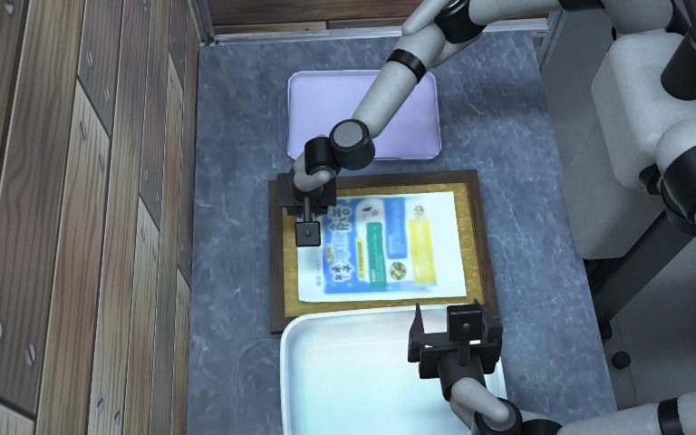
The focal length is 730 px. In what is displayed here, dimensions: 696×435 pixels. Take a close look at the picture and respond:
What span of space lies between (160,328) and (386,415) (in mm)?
400

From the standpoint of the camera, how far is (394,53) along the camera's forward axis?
116.7cm

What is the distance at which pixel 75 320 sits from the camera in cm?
71.6

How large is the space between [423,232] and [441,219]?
0.04m

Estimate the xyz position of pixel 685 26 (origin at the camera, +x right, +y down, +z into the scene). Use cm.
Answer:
(49.6, -28.0, 107.4)

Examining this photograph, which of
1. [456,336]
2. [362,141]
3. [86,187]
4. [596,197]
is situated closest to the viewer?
[86,187]

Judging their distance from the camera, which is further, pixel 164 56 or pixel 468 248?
pixel 468 248

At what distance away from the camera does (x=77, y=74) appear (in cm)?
76.7

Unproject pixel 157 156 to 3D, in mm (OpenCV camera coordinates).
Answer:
(-293, -94, 1123)

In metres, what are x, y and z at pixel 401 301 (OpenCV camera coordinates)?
(0.094, 0.148, 1.292)

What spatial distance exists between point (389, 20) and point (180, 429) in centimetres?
97.4

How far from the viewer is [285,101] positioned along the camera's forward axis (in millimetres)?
1501

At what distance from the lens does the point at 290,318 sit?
127.1 centimetres

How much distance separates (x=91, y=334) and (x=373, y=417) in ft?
1.92

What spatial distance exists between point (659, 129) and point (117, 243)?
695 mm

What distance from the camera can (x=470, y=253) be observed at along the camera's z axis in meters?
1.33

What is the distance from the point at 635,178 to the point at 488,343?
1.006 feet

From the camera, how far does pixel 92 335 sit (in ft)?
2.51

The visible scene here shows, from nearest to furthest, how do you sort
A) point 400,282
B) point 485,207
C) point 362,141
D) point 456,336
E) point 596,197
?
point 456,336 → point 362,141 → point 596,197 → point 400,282 → point 485,207

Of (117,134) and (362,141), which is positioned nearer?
(117,134)

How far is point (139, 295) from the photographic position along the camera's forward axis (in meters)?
0.96

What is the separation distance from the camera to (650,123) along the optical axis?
947 mm

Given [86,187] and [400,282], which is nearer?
[86,187]
